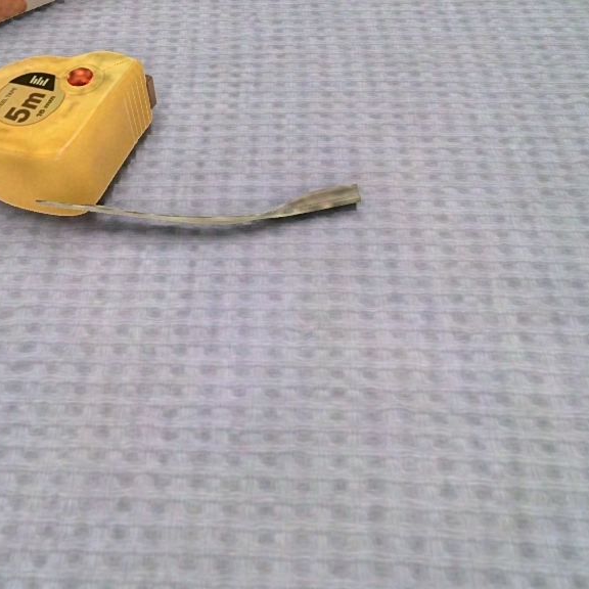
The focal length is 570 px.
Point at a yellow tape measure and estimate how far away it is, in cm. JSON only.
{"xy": [46, 111], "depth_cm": 23.0}
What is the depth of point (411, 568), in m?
0.168
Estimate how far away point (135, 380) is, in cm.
20.5
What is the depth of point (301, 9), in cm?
32.6
